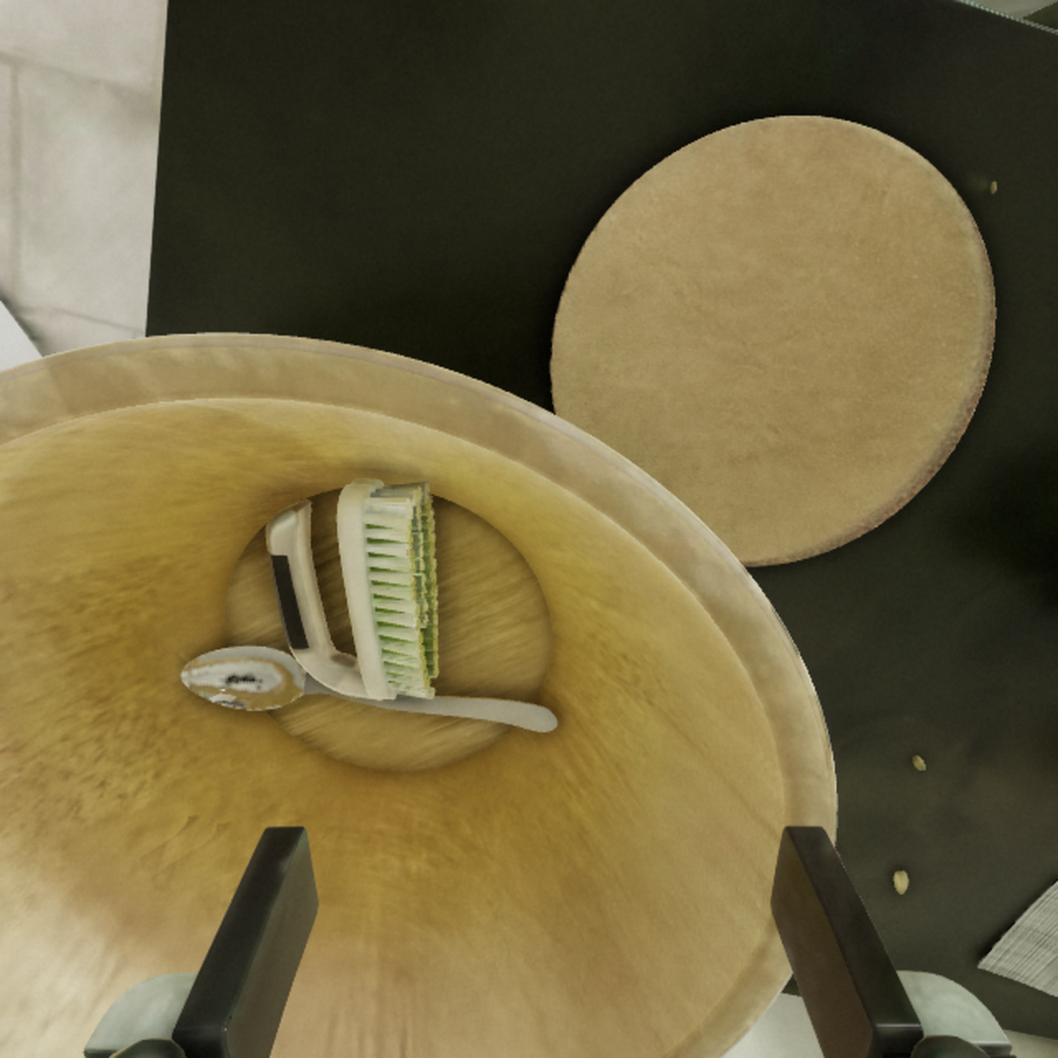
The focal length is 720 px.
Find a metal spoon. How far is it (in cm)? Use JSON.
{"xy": [275, 686], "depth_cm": 33.8}
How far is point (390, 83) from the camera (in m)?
0.269
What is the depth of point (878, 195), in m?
0.275
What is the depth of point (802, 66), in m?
0.267
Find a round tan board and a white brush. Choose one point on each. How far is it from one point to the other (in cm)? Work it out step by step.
Round tan board: pixel (676, 336), depth ≈ 29.4 cm
White brush: pixel (394, 662), depth ≈ 30.2 cm
Difference in the image plane ≈ 17.9 cm
Depth difference = 30.2 - 29.4 = 0.8 cm
Straight-line distance = √(difference in the image plane² + depth difference²) = √(17.9² + 0.8²) = 17.9 cm
